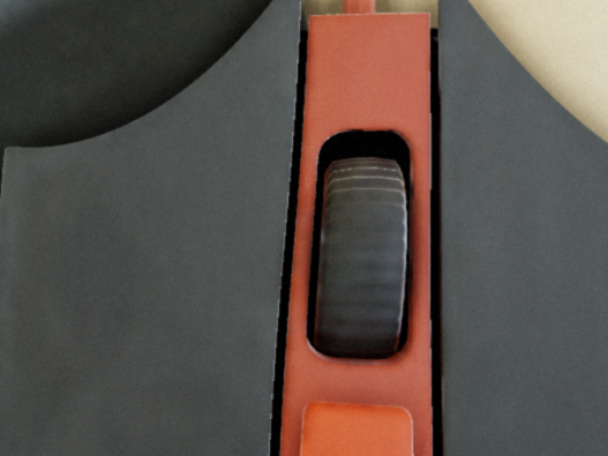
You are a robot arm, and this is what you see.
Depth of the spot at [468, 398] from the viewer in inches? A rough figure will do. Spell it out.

Three inches

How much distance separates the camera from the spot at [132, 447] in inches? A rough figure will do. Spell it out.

Three inches

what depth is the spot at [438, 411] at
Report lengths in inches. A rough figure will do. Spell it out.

Three inches

